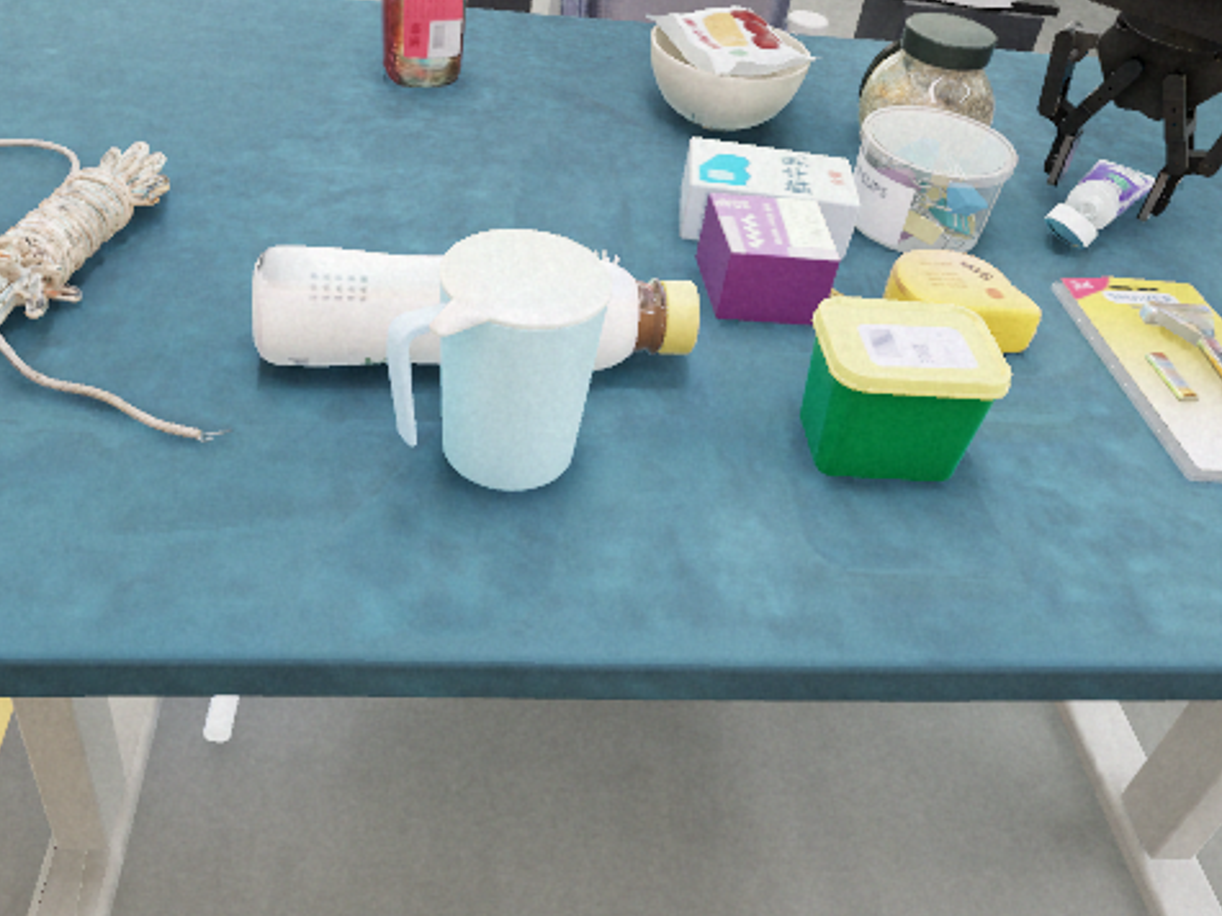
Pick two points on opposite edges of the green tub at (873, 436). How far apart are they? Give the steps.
Real size: about 8.3 cm
Edge pixels: (803, 398), (962, 456)
Size in the image = sqrt((962 - 803)^2 + (456 - 398)^2) = 169 px
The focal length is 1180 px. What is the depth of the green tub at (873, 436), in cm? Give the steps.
Depth = focal length * real size / size in the image = 1180 * 8.3 / 169 = 58.0 cm
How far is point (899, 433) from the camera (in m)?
0.574
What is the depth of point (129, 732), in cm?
124.6
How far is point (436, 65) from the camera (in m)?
0.877
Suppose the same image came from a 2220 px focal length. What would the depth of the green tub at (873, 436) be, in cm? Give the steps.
Depth = focal length * real size / size in the image = 2220 * 8.3 / 169 = 109.0 cm
